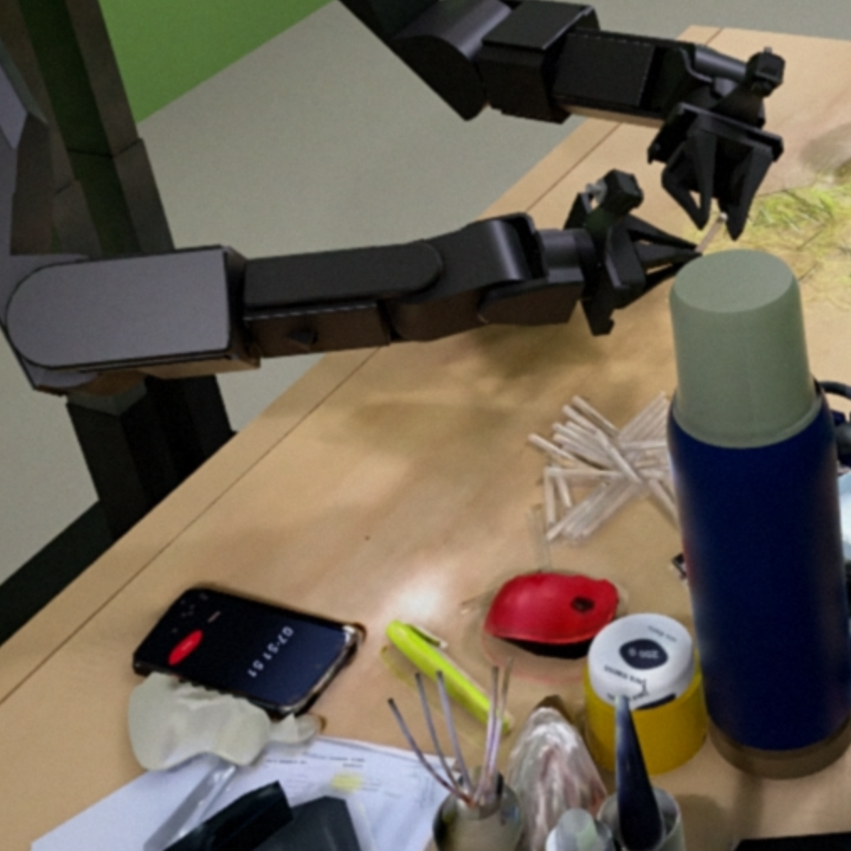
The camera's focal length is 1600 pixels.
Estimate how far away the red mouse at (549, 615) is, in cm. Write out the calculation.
Actual span: about 5.9 cm
Opposite edges: (545, 657), (555, 573)
Span in pixels = sqrt((555 - 545)^2 + (657 - 573)^2) = 85 px
Depth = focal length * actual span / span in pixels = 1600 * 5.9 / 85 = 111.1 cm
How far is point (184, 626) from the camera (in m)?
1.178
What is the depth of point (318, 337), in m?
1.223
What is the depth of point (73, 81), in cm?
162.8
